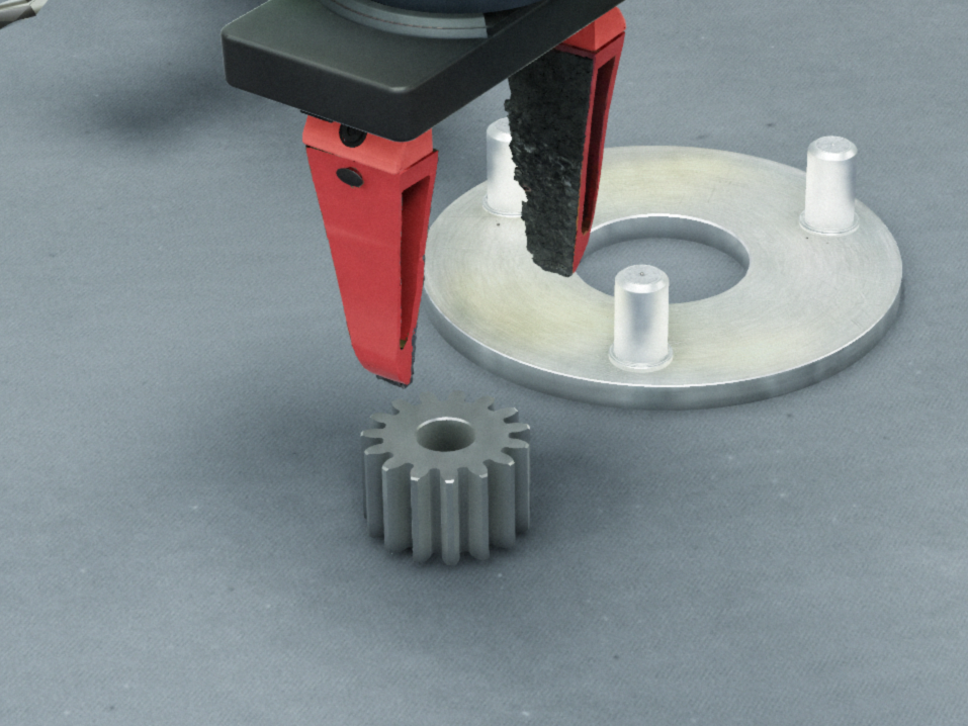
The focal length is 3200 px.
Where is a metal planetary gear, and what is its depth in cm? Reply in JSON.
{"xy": [442, 477], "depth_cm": 78.2}
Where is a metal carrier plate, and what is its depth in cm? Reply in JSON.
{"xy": [510, 306], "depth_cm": 88.7}
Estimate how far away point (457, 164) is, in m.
0.974
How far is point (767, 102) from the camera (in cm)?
101.1
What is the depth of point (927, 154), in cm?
98.4
